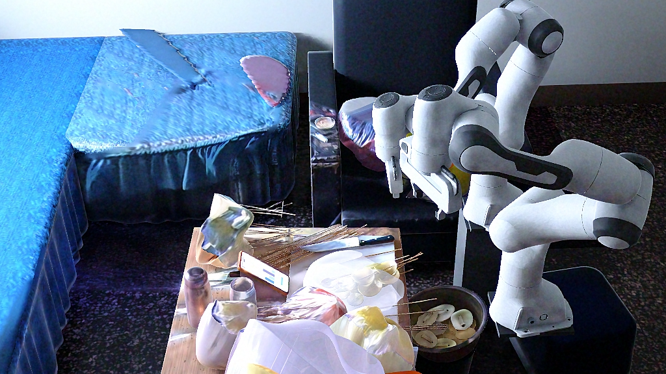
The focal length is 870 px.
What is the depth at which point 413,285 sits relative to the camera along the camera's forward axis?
3.17m

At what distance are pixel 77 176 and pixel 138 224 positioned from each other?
0.38m

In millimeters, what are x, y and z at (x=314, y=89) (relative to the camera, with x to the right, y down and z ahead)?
(-69, -365, 3262)

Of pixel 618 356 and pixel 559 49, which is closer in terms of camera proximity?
pixel 618 356

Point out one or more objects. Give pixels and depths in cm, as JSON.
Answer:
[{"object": "kitchen knife", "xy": [327, 244], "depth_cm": 267.4}, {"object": "translucent white sheet", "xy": [349, 279], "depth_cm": 243.2}]

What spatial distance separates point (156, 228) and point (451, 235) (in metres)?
1.19

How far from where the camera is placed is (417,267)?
3258 millimetres

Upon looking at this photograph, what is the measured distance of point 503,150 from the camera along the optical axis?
1.73m

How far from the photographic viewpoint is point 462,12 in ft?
10.65

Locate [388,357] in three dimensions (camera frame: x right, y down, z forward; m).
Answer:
(0.137, 0.419, 2.148)

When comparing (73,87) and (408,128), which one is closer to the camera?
(408,128)

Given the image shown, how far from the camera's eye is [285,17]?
12.866 feet

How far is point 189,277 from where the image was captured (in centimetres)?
232.5

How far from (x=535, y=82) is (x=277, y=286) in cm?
93.4

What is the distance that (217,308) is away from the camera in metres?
2.22

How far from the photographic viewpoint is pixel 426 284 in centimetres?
318.0

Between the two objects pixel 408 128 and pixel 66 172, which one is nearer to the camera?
pixel 408 128

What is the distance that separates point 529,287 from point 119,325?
1.47 meters
